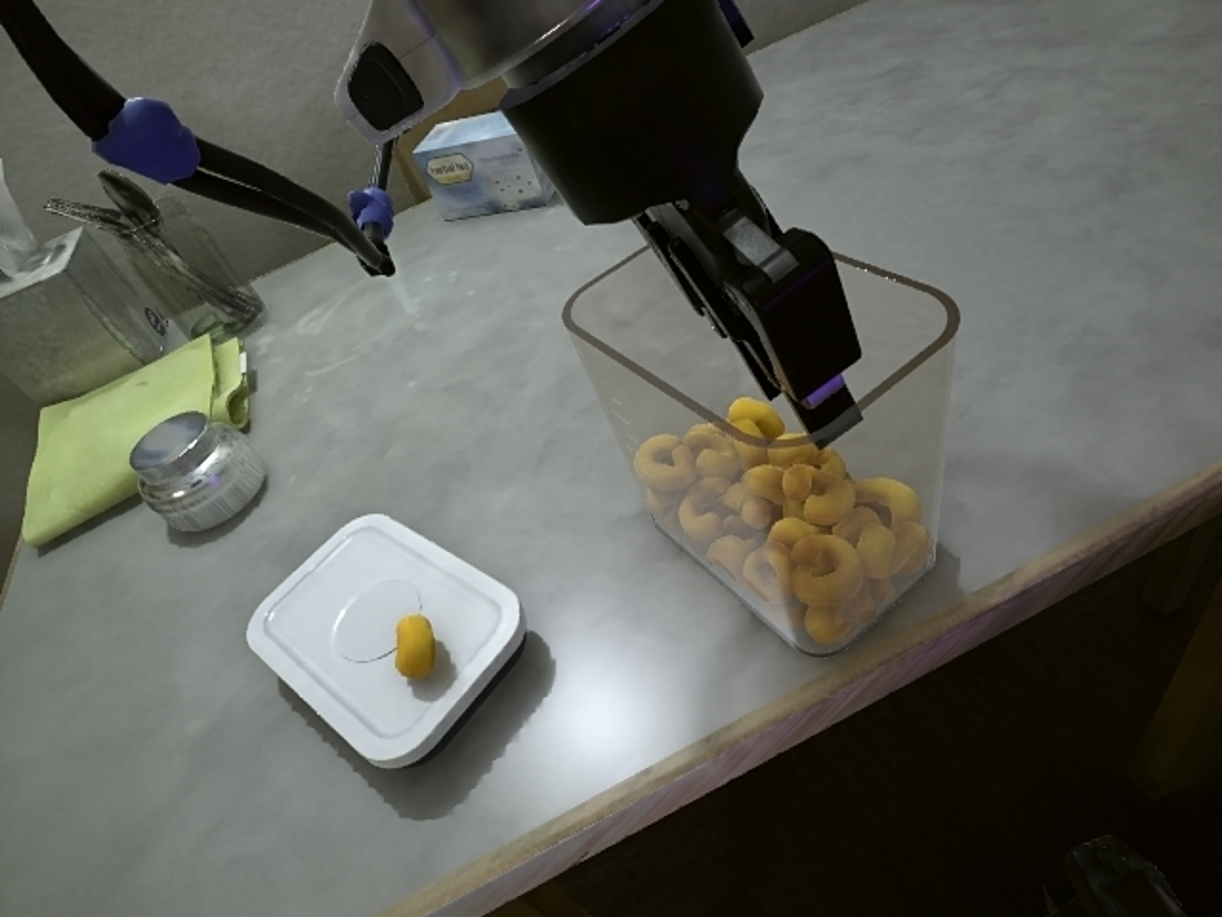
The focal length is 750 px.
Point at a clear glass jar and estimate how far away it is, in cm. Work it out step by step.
Pixel: (189, 262)
Edges: (156, 300), (226, 250)
Span in the image = √((226 - 156)² + (300 - 250)²) = 86 px
True span ≈ 8.0 cm
Distance = focal length · true span / span in the image = 750 · 8.0 / 86 = 69.8 cm
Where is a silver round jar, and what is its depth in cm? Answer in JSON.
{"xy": [212, 503], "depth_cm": 54.8}
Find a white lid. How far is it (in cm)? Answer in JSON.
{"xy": [329, 656], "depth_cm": 40.2}
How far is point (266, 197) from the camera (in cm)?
18.6
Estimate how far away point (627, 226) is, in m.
0.707
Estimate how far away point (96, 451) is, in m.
0.628
